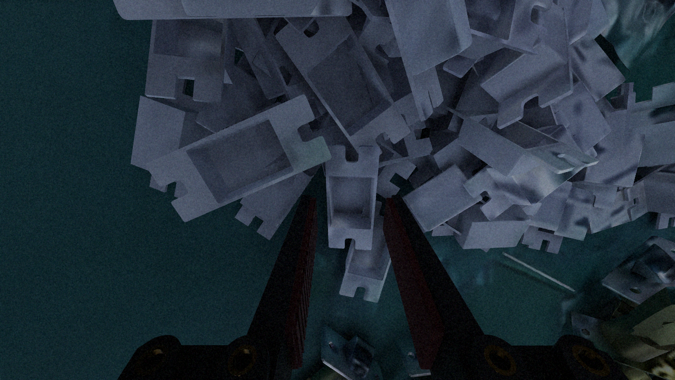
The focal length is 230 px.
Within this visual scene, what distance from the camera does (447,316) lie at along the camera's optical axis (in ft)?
0.21

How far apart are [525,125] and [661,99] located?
0.305 ft

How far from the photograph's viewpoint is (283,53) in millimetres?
95

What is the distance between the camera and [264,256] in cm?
14.7

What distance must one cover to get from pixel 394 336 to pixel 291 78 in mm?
184

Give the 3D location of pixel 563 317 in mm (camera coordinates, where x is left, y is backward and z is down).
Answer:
(-188, -194, 106)

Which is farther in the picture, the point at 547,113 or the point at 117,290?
the point at 117,290

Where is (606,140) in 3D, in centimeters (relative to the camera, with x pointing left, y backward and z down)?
(-16.1, -14.0, -3.0)

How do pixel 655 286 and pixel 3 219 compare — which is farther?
pixel 655 286

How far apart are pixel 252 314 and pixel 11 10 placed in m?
0.19

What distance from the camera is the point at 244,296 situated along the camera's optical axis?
0.15 metres

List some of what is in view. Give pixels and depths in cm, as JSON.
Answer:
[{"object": "white strike box", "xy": [347, 185], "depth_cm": 12.9}]

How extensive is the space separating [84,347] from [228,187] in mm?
152

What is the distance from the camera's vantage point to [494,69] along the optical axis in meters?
0.09

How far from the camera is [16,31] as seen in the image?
10.8cm

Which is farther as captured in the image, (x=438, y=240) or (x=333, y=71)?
(x=438, y=240)

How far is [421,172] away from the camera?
0.476 ft

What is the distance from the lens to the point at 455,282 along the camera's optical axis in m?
0.17
